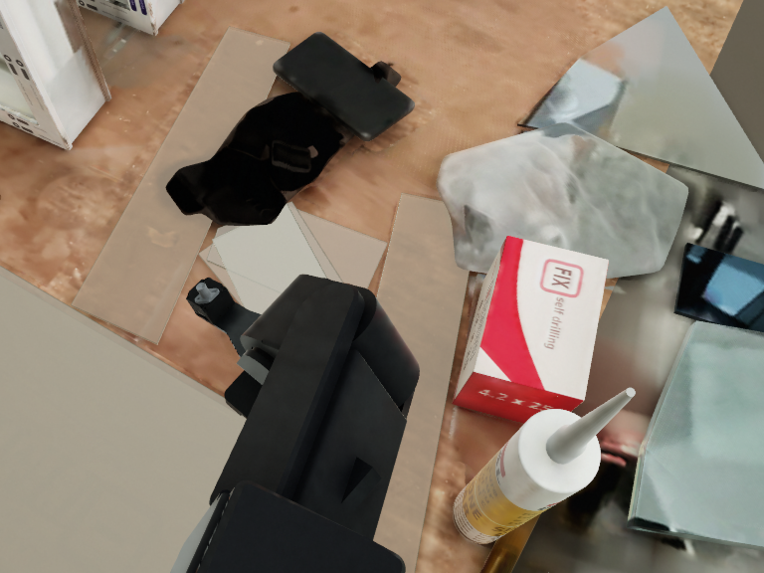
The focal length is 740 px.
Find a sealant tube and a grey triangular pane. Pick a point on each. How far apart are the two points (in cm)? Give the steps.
Sealant tube: pixel (488, 508), depth: about 50.6 cm
Grey triangular pane: pixel (609, 94), depth: about 81.1 cm
Difference across the image: about 41.4 cm
Depth difference = 81.1 - 50.6 = 30.5 cm
Distance = sqrt(difference across the image^2 + depth difference^2) = sqrt(41.4^2 + 30.5^2) = 51.4 cm
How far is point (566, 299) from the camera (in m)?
0.606
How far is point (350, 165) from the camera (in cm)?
76.8
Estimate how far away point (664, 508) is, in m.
0.605
